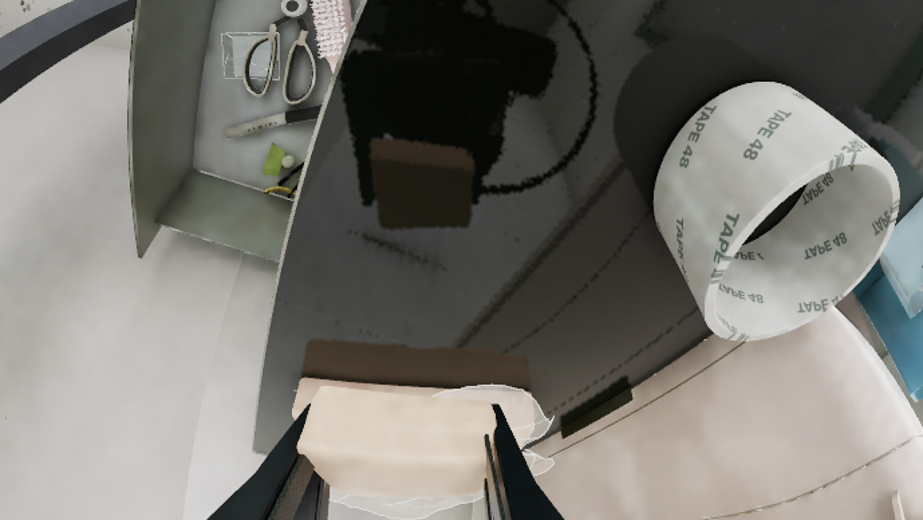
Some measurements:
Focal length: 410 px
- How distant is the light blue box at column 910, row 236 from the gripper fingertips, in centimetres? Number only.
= 26
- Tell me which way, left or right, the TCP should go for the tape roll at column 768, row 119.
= right
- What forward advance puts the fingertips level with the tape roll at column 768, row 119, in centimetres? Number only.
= 2
